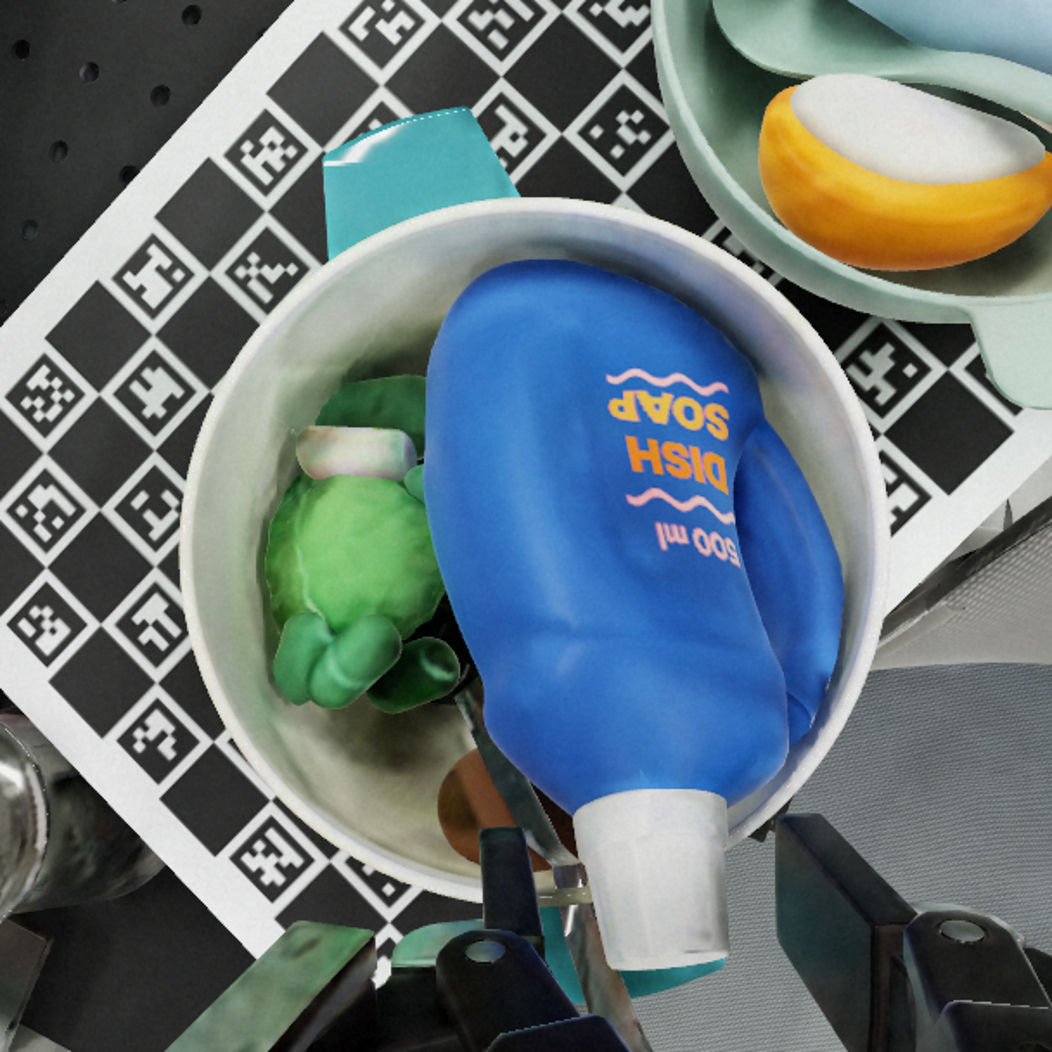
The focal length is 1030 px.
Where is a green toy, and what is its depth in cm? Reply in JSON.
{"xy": [359, 585], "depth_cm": 20.8}
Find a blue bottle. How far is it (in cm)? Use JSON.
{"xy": [634, 590], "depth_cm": 16.5}
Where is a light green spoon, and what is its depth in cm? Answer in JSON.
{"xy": [758, 2], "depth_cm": 22.2}
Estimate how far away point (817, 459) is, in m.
0.200
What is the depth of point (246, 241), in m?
0.248
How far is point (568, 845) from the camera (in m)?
0.198
